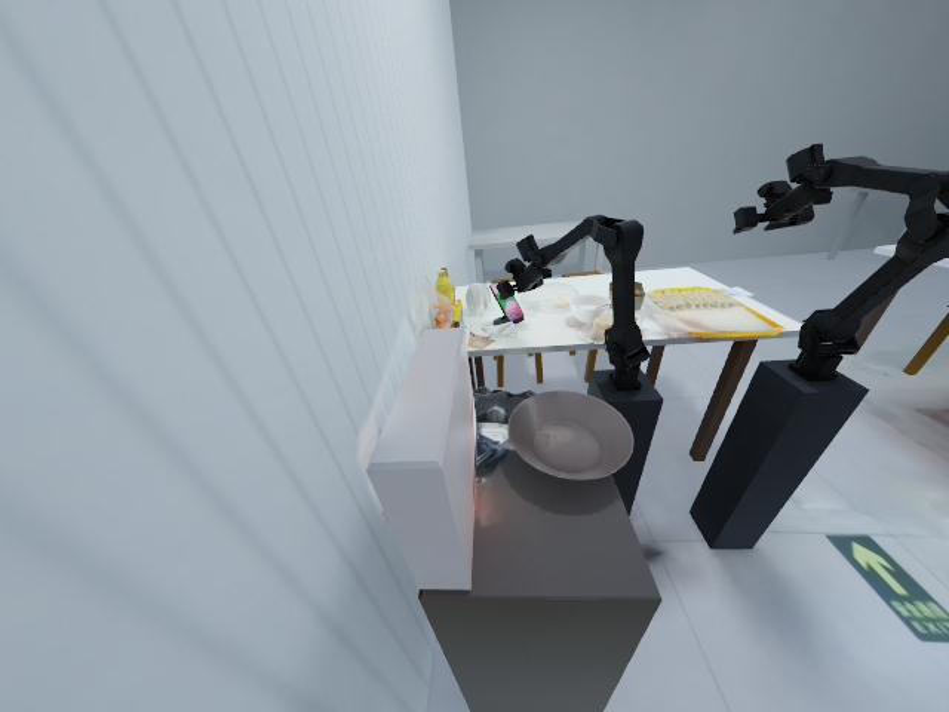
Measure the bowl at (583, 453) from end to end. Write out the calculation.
Physical span ≈ 23.6 cm
Edges: (508, 435), (633, 435)
Apparent span = 633 − 508 = 125 px
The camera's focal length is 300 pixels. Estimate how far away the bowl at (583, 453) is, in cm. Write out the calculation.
Distance from the camera = focal length × physical span ÷ apparent span = 300 × 23.6 ÷ 125 = 56.6 cm
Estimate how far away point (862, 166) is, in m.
0.62
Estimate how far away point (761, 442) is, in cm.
84.9
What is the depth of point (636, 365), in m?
0.76
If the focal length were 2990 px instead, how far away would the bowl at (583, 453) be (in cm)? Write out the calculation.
Distance from the camera = focal length × physical span ÷ apparent span = 2990 × 23.6 ÷ 125 = 564.5 cm
